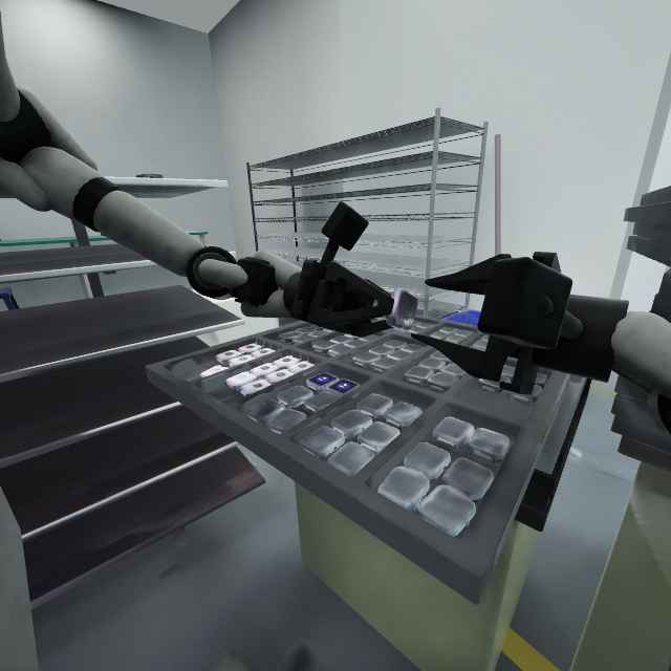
The estimated depth of the spot at [423, 395] from the camera is 45.4 cm.
The spot at [325, 418] sits 41.0 cm from the camera.
From where the picture was taken, the spot at [462, 395] is about 48.2 cm away.
In the depth comparison of the spot at [111, 385] and the spot at [405, 353], the closer one is the spot at [405, 353].
